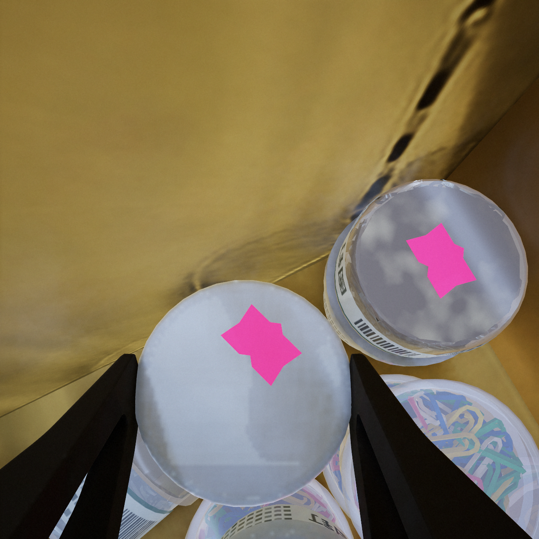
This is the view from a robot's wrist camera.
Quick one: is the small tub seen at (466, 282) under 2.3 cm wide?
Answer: no
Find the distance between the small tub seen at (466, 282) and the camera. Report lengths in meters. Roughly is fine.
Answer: Around 0.13 m.
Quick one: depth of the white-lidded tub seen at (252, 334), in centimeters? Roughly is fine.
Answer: Its depth is about 12 cm.
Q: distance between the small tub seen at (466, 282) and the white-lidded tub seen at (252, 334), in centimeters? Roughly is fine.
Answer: Just about 6 cm.
